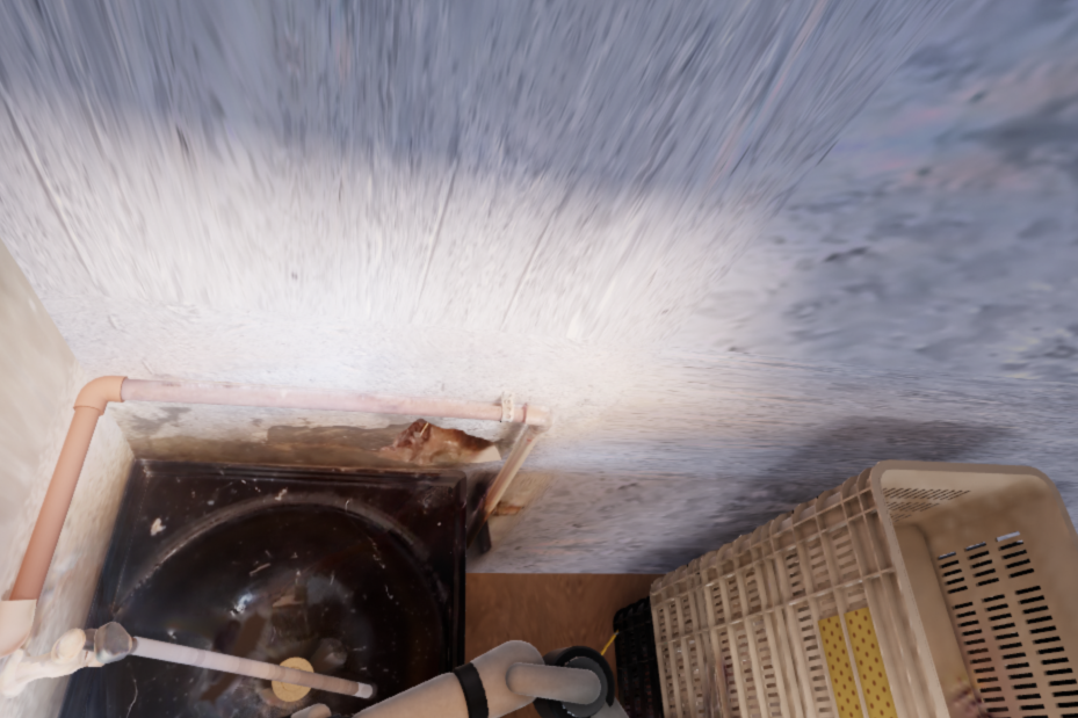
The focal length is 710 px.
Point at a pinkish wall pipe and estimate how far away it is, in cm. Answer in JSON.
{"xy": [472, 407], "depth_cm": 94.2}
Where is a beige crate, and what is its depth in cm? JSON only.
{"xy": [897, 660], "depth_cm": 94.7}
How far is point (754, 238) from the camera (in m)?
0.68
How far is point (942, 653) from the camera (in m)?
1.21
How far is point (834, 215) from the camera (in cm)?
65.5
